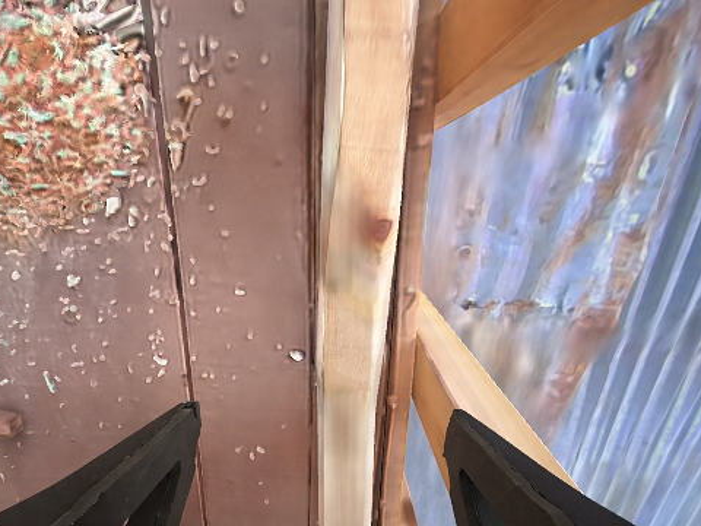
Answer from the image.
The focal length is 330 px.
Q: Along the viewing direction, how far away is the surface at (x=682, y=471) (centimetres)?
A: 121.5cm from the camera.
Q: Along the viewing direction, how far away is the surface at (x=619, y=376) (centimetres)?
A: 100.2cm from the camera.
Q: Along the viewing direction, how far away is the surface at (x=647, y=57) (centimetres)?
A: 60.2cm from the camera.
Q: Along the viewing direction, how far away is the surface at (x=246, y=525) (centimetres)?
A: 27.3cm from the camera.
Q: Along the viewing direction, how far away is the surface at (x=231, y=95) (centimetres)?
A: 18.9cm from the camera.
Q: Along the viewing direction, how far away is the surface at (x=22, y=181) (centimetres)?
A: 18.7cm from the camera.
